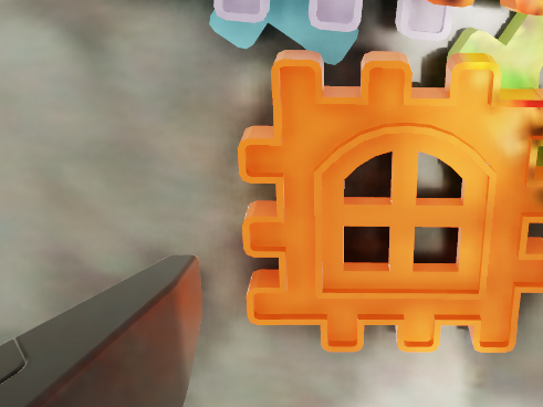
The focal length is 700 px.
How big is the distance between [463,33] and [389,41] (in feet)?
0.041

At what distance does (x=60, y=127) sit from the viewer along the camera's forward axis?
124 millimetres

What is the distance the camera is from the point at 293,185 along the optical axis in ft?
0.383

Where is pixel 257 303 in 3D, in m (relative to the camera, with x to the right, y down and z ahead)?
(-0.002, 0.018, 0.128)

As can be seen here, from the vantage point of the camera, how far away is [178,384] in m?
0.100

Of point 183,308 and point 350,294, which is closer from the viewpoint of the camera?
point 183,308

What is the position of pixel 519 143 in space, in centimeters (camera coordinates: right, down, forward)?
(4.0, -1.0, 10.9)

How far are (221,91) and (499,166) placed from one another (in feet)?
0.159

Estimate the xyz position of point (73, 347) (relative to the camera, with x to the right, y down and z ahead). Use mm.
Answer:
(-20, 15, 77)

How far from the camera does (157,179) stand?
0.414 feet

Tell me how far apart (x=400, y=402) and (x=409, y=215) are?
1.73 inches

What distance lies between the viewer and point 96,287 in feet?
0.438

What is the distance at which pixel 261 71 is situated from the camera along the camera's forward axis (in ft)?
0.390

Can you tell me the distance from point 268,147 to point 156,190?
24 millimetres

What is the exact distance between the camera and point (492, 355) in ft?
0.444

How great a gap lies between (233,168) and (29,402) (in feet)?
0.214

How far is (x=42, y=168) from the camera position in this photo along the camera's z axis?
126 mm

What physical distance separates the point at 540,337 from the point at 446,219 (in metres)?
0.038

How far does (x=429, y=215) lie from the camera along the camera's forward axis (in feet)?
0.381
